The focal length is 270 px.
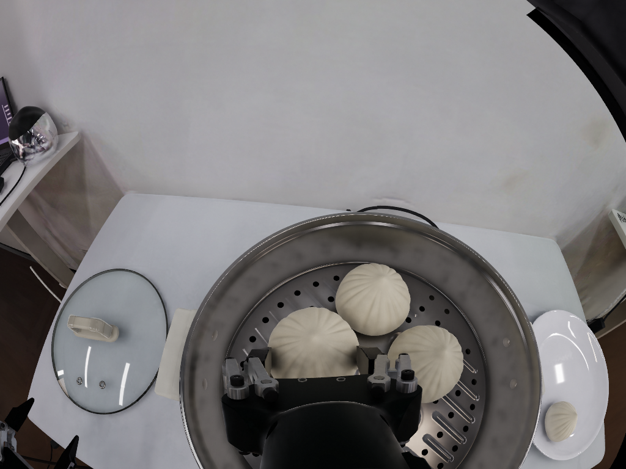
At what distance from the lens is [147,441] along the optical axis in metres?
0.264

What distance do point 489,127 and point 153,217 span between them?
706mm

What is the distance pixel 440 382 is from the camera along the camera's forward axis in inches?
7.44

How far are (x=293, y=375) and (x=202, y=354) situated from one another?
0.244 feet

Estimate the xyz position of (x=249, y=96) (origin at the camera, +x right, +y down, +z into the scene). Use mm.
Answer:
(-106, -230, 402)

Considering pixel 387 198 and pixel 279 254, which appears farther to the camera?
pixel 387 198

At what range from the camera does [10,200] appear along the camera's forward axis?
302 millimetres

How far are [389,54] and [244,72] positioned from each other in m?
0.226

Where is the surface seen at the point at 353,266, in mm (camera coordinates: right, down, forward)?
(47, 37, 312)

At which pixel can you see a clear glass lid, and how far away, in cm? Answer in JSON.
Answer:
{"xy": [112, 341], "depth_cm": 33.3}

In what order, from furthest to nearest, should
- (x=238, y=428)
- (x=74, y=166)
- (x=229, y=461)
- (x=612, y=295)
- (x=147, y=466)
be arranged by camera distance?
1. (x=612, y=295)
2. (x=74, y=166)
3. (x=147, y=466)
4. (x=229, y=461)
5. (x=238, y=428)

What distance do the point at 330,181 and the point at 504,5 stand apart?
17.78 inches

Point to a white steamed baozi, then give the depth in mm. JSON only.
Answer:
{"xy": [362, 307], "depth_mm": 238}

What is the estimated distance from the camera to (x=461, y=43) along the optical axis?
0.937 ft

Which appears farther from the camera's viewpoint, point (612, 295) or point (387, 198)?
point (612, 295)

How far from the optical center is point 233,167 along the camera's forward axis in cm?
52.5

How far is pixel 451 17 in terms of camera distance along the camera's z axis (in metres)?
0.259

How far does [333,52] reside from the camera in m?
0.335

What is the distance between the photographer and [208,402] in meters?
0.181
